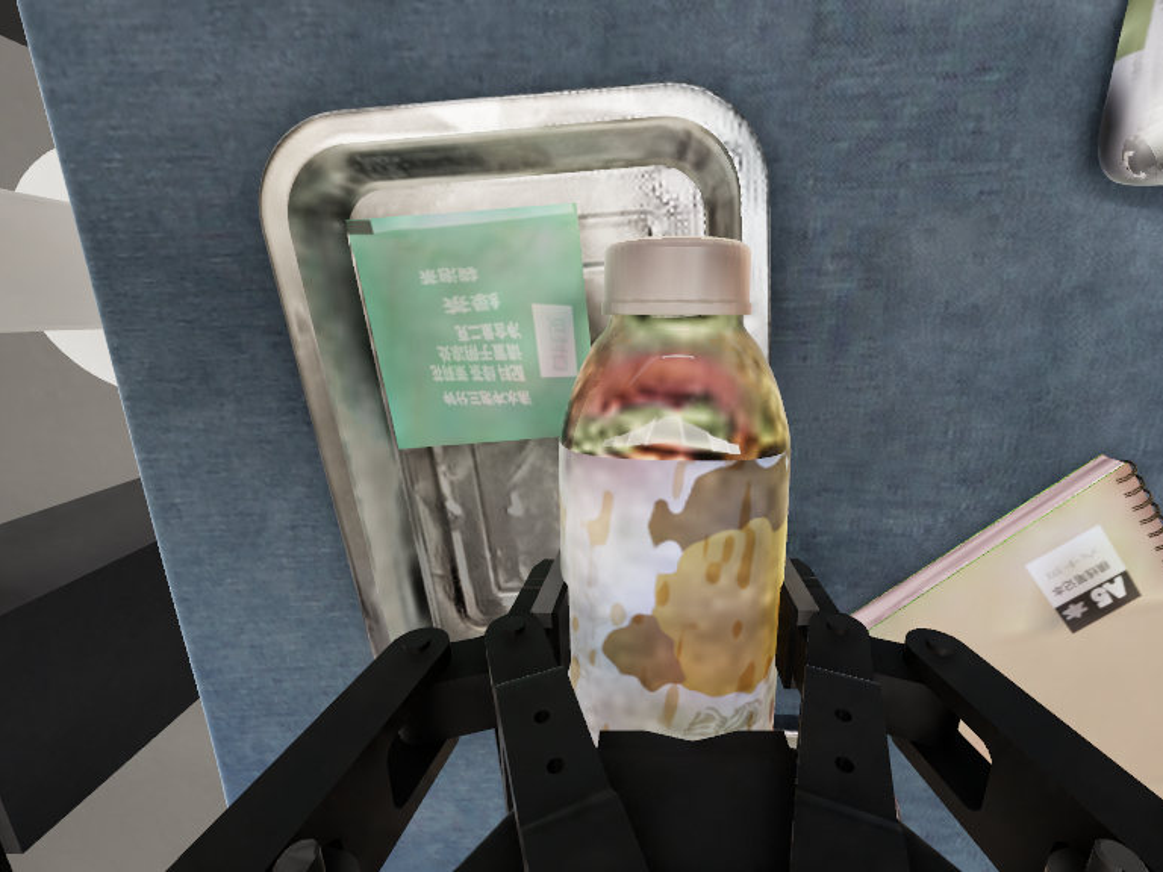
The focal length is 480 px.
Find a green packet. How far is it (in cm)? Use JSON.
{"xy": [447, 324], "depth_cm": 18.8}
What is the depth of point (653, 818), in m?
0.07
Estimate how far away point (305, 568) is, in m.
0.23
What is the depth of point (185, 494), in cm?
21.7
